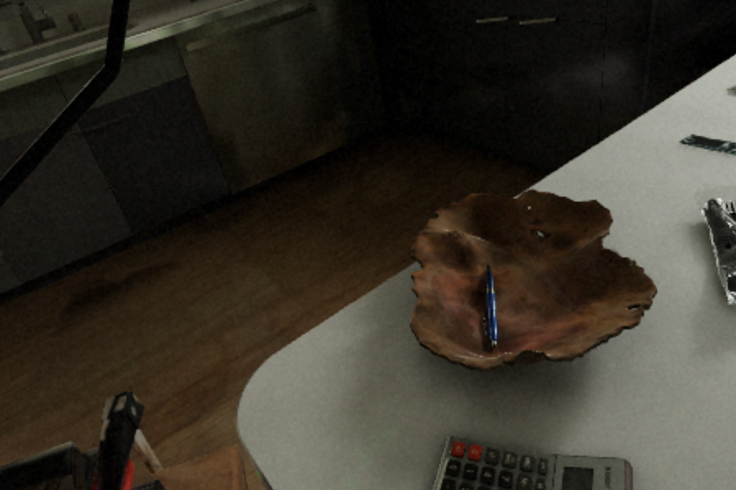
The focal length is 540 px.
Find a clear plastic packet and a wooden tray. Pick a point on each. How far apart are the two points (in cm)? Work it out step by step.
Clear plastic packet: at (720, 212), depth ~ 63.9 cm
Wooden tray: at (554, 284), depth ~ 60.3 cm
Offset across the image ~ 22.5 cm
Depth offset = 63.9 - 60.3 = 3.6 cm
Distance = sqrt(offset across the image**2 + depth offset**2) = sqrt(22.5**2 + 3.6**2) = 22.8 cm
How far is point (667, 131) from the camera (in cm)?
86.4
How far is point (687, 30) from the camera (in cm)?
161.8
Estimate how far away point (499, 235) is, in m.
0.69
